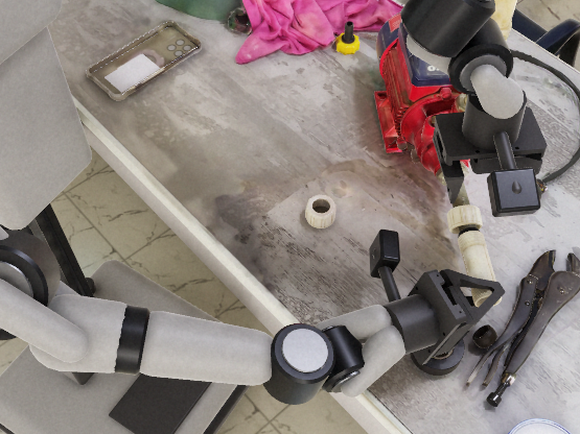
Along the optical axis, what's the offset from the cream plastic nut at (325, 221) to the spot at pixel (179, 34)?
21.4 cm.
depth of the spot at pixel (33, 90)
90.2 cm.
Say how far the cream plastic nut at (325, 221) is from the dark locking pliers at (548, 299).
28.6 cm.
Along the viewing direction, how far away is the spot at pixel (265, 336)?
69.9 cm.
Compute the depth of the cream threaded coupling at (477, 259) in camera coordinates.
82.7 cm.
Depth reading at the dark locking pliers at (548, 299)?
86.4 cm.
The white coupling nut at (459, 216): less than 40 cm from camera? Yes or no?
No.
